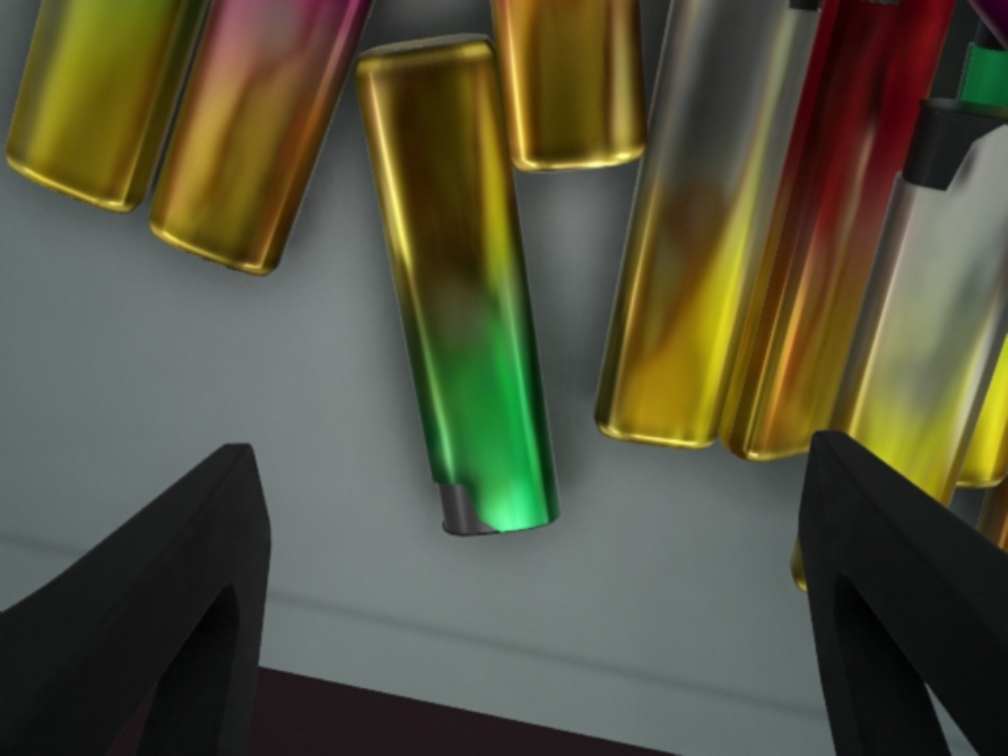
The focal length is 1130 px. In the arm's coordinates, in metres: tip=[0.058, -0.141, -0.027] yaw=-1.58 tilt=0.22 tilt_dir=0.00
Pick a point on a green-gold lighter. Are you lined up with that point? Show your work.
Green-gold lighter: at (495, 449)
Spot straight below the gripper: (530, 268)
Gap right in the picture ≈ -0.007 m
Gap up in the picture ≈ -0.027 m
Picture right, in the arm's axes = (cos(yaw), sin(yaw)) = (cos(-1.58), sin(-1.58)) = (-0.009, -1.000)
Picture up, in the arm's axes = (-sin(yaw), cos(yaw)) = (1.000, -0.009)
Move = gap right × picture right + gap up × picture up = -0.007 × (-0.009, -1.000) + (-0.027) × (1.000, -0.009) = (-0.027, 0.007) m
Target = tip + move = (0.058, -0.141) + (-0.027, 0.007) = (0.031, -0.134) m
Length of the move = √((-0.027)² + 0.007²) = 0.028 m
Lined up (within 0.02 m)? 0.028 ≥ 0.02, so no
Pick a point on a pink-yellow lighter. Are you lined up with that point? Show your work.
Pink-yellow lighter: at (255, 159)
Spot straight below the gripper: (530, 268)
Gap right in the picture ≈ -0.039 m
Gap up in the picture ≈ 0.022 m
Picture right, in the arm's axes = (cos(yaw), sin(yaw)) = (cos(-1.58), sin(-1.58)) = (-0.009, -1.000)
Picture up, in the arm's axes = (-sin(yaw), cos(yaw)) = (1.000, -0.009)
Move = gap right × picture right + gap up × picture up = -0.039 × (-0.009, -1.000) + 0.022 × (1.000, -0.009) = (0.022, 0.039) m
Target = tip + move = (0.058, -0.141) + (0.022, 0.039) = (0.080, -0.102) m
Length of the move = √(0.022² + 0.039²) = 0.045 m
Lined up (within 0.02 m)? 0.045 ≥ 0.02, so no
